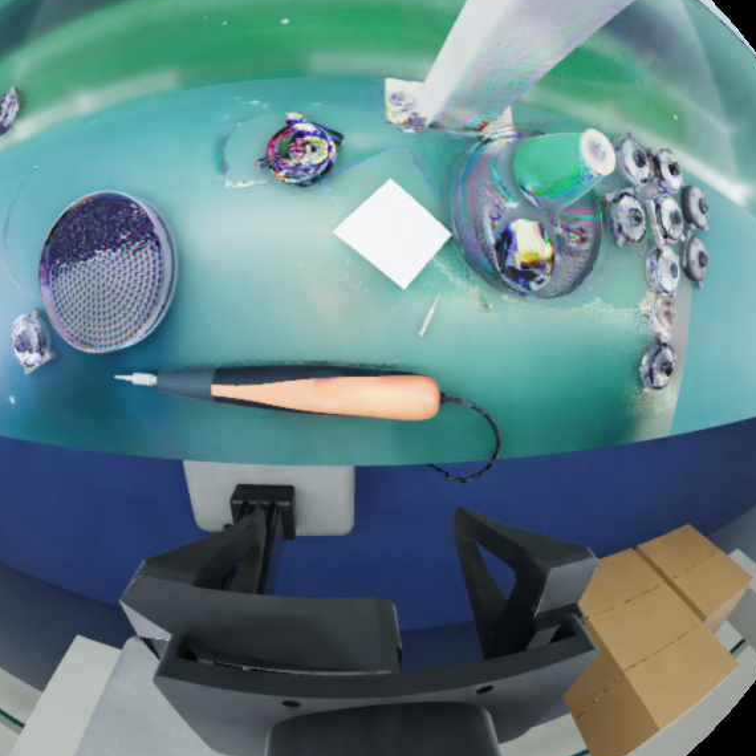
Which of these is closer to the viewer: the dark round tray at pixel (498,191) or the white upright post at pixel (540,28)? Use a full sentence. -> Comparing how far the dark round tray at pixel (498,191) and the white upright post at pixel (540,28) are from the camera, the nearer is the white upright post.
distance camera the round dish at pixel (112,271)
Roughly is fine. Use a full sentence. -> From the lens, the round dish at pixel (112,271) is about 0.24 meters away.
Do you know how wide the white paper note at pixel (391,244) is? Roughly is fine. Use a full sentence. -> A gripper closing on the white paper note at pixel (391,244) needs an opening of about 0.06 meters.
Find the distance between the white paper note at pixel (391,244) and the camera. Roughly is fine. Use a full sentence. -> The camera is separated from the white paper note at pixel (391,244) by 0.25 meters.
